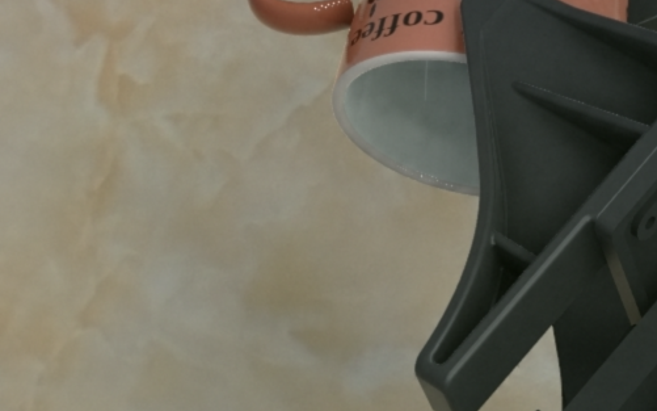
Estimate the camera's range to the point at x=321, y=202. -> around 1.20 m
Can you tell how far the point at x=148, y=168 is from the camera? -> around 1.21 m
For this image, determine the depth of the point at x=143, y=12. -> around 1.23 m
Estimate how far from the lens the point at x=310, y=251 is. -> around 1.20 m
Camera distance of the point at x=179, y=403? -> around 1.18 m
